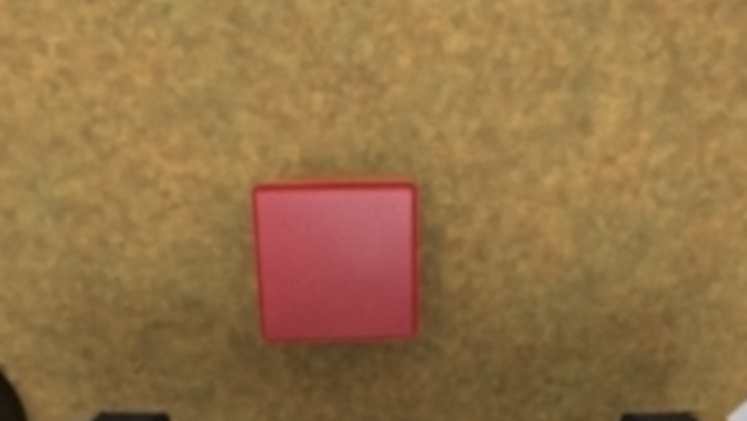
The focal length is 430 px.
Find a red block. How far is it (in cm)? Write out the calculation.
Position in the image: (363, 278)
Endpoints: (335, 174), (335, 339)
Apparent size = 339 - 174 = 165 px
True size ≈ 3.9 cm
Distance from the camera = focal length * true size / apparent size = 430 * 3.9 / 165 = 10.2 cm
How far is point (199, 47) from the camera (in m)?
0.119
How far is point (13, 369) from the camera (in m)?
0.132
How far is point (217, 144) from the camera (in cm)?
12.3
